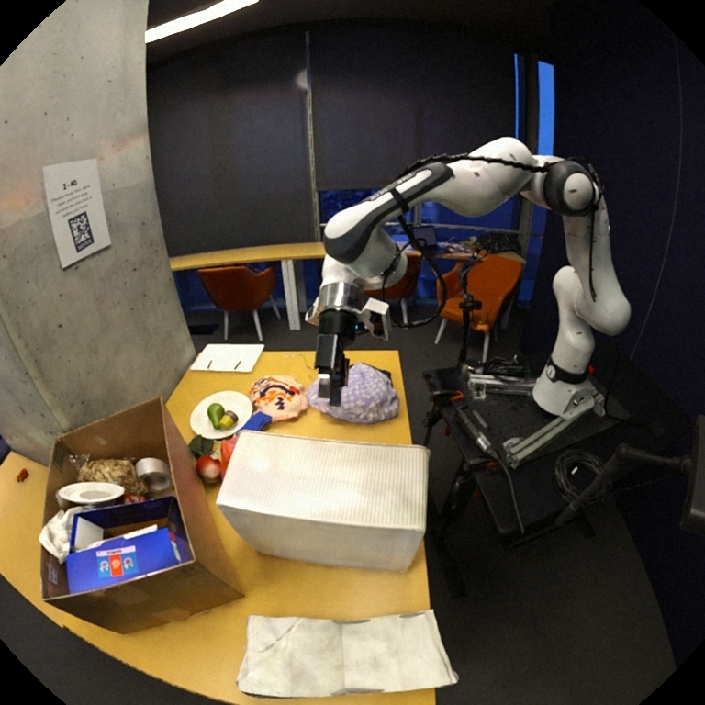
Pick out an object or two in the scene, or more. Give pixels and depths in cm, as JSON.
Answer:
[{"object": "peach printed cloth", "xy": [272, 393], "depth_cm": 100.8}, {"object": "white towel", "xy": [301, 661], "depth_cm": 36.2}, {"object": "storage basket", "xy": [387, 510], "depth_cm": 44.5}]

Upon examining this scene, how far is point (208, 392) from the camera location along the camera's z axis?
1.12 m

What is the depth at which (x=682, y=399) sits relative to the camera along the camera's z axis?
0.85 meters

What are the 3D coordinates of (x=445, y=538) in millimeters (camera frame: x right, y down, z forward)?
(412, 823, 1174)

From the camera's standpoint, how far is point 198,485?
71.1 centimetres

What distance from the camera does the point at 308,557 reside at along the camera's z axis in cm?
58.8

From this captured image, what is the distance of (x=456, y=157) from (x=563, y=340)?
550 mm

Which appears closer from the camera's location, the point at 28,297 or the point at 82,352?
the point at 28,297

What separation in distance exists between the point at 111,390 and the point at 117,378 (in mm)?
48

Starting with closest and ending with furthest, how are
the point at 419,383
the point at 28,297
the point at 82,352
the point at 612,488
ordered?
the point at 28,297 < the point at 82,352 < the point at 612,488 < the point at 419,383

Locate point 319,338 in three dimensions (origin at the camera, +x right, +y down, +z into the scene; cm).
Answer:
(-5.4, -2.4, 52.0)

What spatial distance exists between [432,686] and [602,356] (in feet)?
4.33

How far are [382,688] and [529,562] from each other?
1181 millimetres

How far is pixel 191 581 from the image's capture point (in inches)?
15.39

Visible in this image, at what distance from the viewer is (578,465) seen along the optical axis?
2.146 ft

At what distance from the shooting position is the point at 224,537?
64.5cm

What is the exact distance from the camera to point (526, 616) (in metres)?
0.87

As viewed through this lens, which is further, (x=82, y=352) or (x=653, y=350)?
(x=653, y=350)
